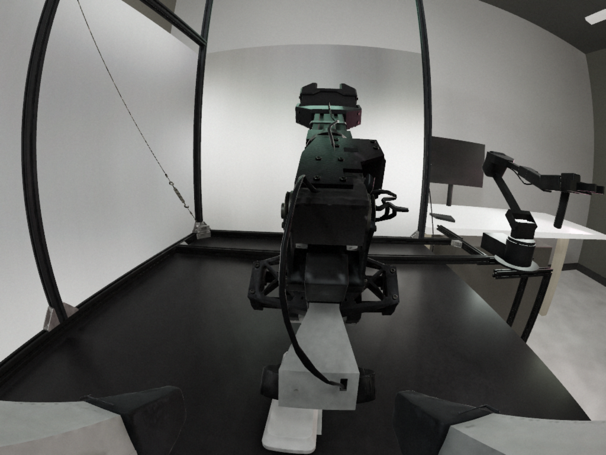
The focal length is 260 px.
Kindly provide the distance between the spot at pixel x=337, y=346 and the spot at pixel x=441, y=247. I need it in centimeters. 128.3 cm
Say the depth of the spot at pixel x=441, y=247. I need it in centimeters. 124.9 cm
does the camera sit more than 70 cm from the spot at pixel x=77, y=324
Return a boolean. false
